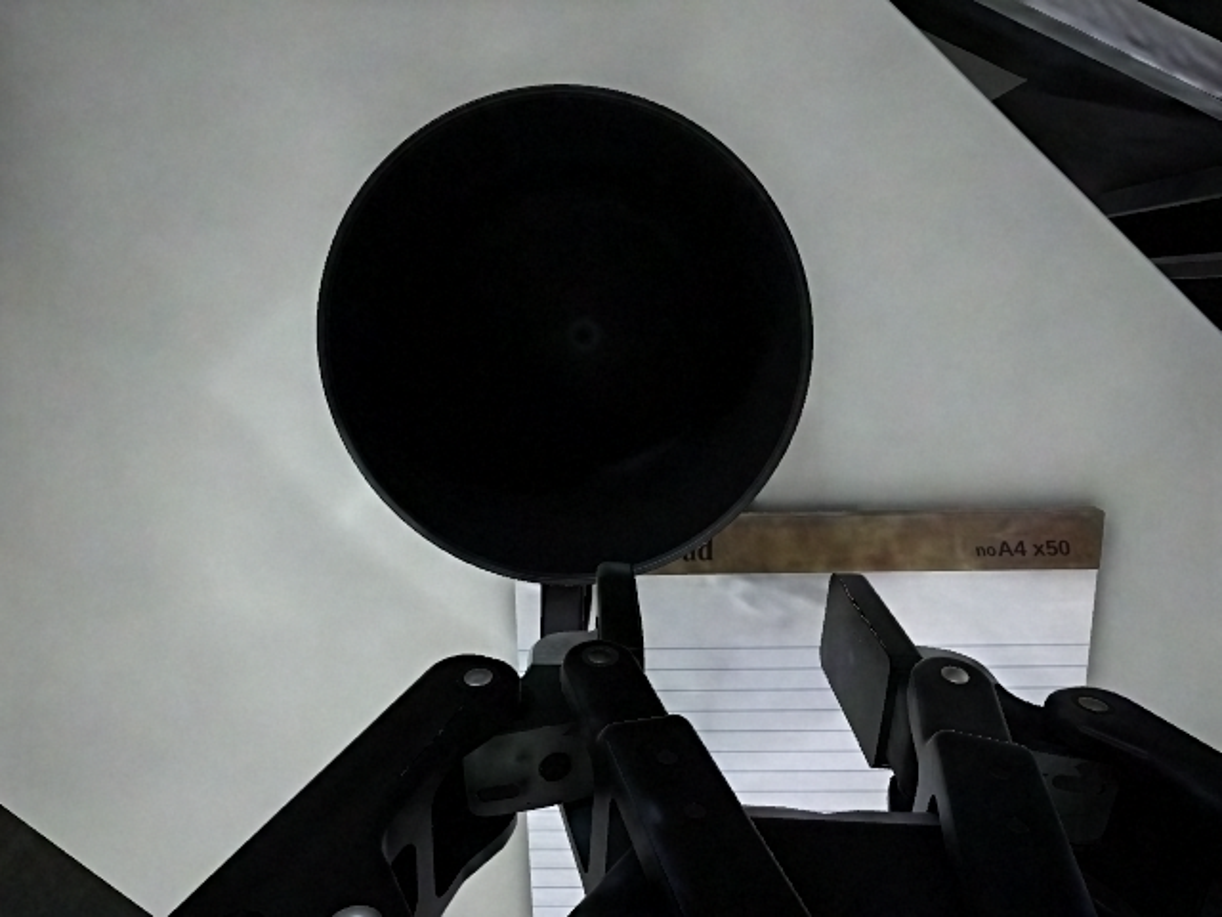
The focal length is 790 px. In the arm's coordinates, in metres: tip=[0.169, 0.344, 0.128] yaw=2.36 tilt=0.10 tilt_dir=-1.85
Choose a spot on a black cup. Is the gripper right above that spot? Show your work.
Black cup: pixel (598, 346)
Where the gripper would land: (690, 476)
Error right in the image: about -0.037 m
Error up in the image: about 0.047 m
Image right, in the arm's axes = (cos(yaw), sin(yaw)) = (cos(2.36), sin(2.36)) = (-0.710, 0.704)
Image up, in the arm's axes = (-sin(yaw), cos(yaw)) = (-0.704, -0.710)
Move = error right * image right + error up * image up = -0.037 * (-0.710, 0.704) + 0.047 * (-0.704, -0.710) = (-0.007, -0.059) m
New position = tip + move = (0.169, 0.344) + (-0.007, -0.059) = (0.162, 0.285) m
Distance to move = sqrt((-0.007)^2 + (-0.059)^2) = 0.059 m
Lined up (within 0.02 m)? 0.059 >= 0.02, so no
